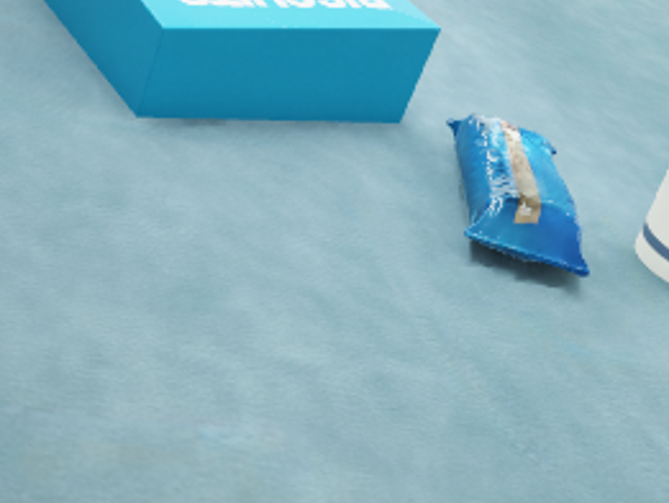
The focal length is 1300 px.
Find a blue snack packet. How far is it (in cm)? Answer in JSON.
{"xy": [498, 155], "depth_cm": 62.3}
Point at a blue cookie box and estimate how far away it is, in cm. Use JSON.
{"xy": [265, 21], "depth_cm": 61.5}
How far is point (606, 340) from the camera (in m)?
0.57
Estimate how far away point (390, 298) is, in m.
0.54
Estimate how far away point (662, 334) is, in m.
0.59
